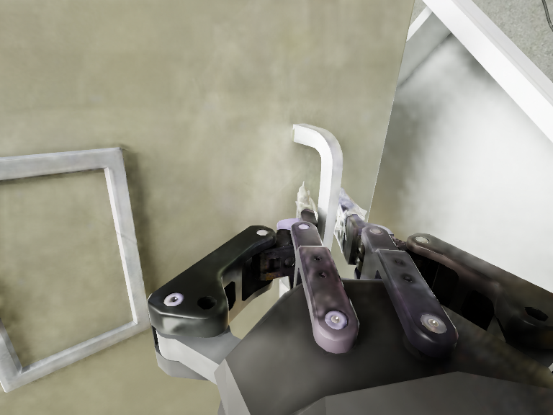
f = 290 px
### Measure how far the spot at pixel (x=29, y=60) and the spot at pixel (x=362, y=340) are from each other. I need it in m. A rough figure will do. Digits only.
0.12

### quick q: the spot at pixel (x=29, y=60) under 0.058 m from the cam? Yes or no?
No

### By how much does the camera's distance to the spot at pixel (x=480, y=219) exceed its distance to the spot at pixel (x=371, y=337) (m)? A rough figure will do. Digits only.
0.34

### What's the z-distance of the spot at pixel (x=286, y=105) from the camera (m)? A rough figure will do. Digits only.
0.15

### how far the spot at pixel (x=409, y=146) from the spot at pixel (x=286, y=105)
I need it in m. A rough figure will do. Digits only.
0.39

### Can you see whether the spot at pixel (x=409, y=146) or the spot at pixel (x=362, y=340) is farther from the camera?
spot at pixel (x=409, y=146)

### how about the spot at pixel (x=345, y=386), is it farther than 0.15 m from the camera
Yes or no?
No

### What is the Euclidean distance between the spot at pixel (x=480, y=219) and the spot at pixel (x=371, y=337) (m)? A rough figure will do. Digits only.
0.43

